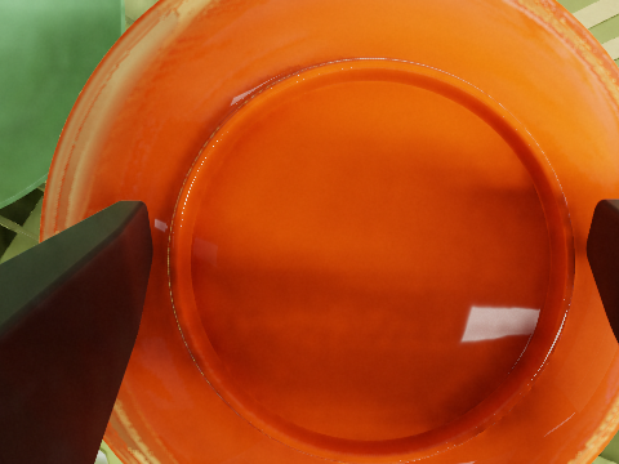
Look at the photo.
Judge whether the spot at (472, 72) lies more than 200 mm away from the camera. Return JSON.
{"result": false}

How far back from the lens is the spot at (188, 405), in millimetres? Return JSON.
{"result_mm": 118}

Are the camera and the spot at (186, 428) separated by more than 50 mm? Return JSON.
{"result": true}

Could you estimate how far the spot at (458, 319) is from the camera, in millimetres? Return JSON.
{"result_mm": 113}

